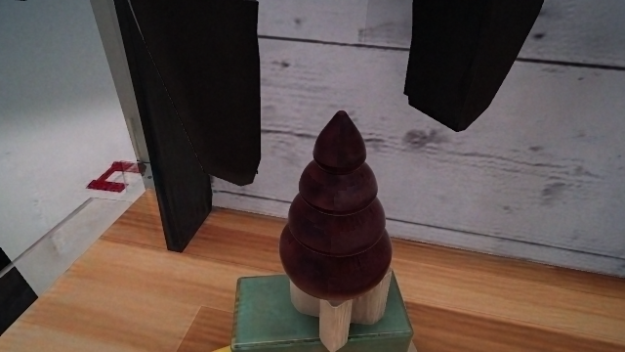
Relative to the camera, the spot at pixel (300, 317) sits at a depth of 128 millimetres.
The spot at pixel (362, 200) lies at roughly 91 millimetres from the camera.
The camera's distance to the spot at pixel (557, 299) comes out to 206 millimetres.
